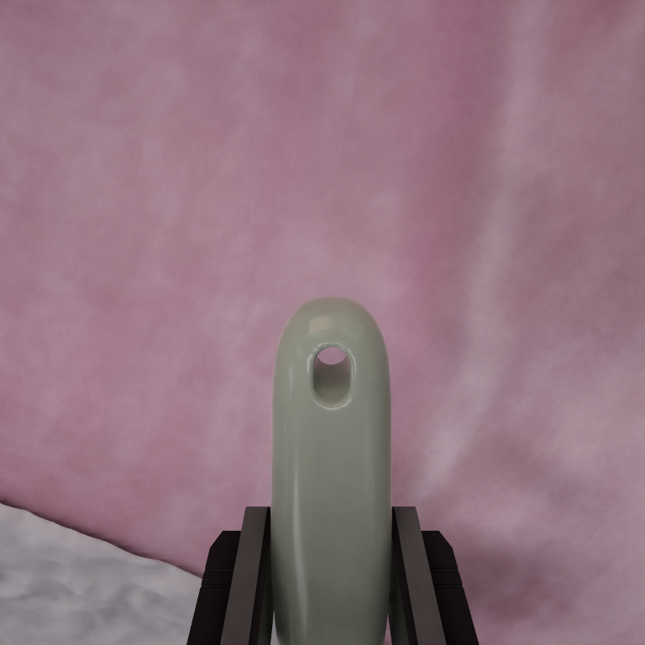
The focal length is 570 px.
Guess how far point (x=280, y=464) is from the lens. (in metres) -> Approx. 0.118 meters.
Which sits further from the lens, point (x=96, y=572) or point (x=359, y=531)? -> Point (x=96, y=572).
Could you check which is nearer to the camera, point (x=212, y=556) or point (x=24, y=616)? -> Point (x=212, y=556).
